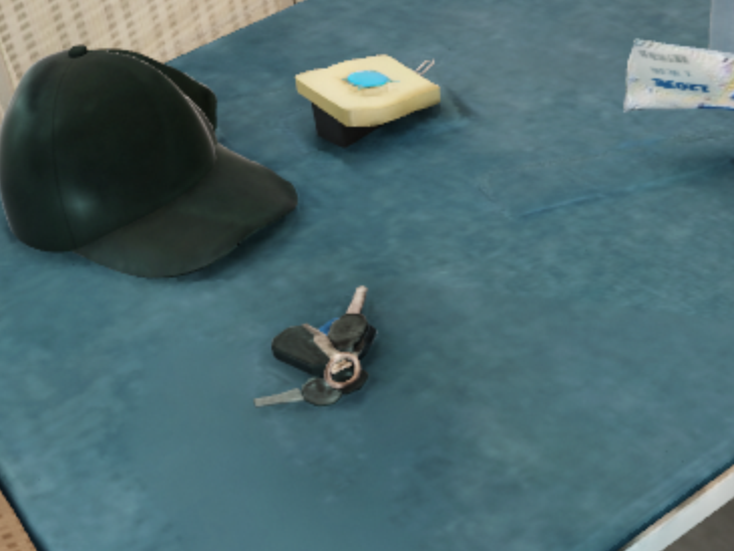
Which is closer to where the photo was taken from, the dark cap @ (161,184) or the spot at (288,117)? The dark cap @ (161,184)
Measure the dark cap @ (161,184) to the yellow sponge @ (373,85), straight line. 0.202 meters
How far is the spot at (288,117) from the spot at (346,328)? 0.314 meters
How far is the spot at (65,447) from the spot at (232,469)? 0.117 meters
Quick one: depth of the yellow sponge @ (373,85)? 1.012 meters
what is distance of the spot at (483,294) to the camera 0.853 meters
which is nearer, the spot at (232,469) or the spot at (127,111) The spot at (232,469)
